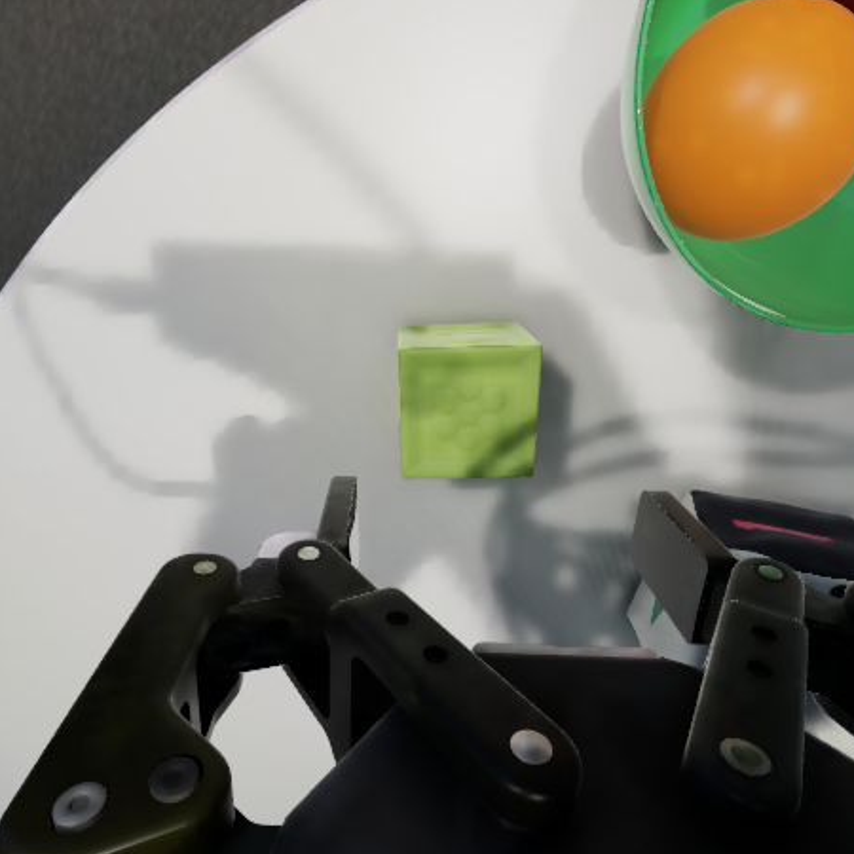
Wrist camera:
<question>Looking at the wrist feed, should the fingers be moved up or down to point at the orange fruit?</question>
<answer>Up.</answer>
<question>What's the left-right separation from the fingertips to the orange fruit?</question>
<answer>90 millimeters right.</answer>
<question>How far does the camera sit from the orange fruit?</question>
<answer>170 millimeters.</answer>
